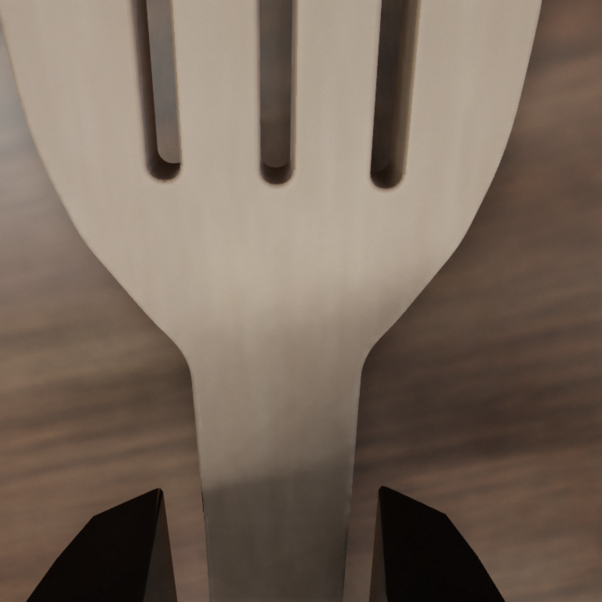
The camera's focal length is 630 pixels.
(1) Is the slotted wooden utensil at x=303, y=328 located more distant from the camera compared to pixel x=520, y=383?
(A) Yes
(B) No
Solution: B
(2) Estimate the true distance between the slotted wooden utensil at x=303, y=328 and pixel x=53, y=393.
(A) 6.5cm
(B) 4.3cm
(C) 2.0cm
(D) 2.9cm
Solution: A
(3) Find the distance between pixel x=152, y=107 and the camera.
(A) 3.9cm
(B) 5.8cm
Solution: B
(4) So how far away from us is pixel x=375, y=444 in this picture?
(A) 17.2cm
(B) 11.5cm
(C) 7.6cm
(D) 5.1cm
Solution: B
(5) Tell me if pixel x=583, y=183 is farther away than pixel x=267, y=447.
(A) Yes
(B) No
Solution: A
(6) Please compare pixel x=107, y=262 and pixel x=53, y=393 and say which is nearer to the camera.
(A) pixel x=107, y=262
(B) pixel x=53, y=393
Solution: A
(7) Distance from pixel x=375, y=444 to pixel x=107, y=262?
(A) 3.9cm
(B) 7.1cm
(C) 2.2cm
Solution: B
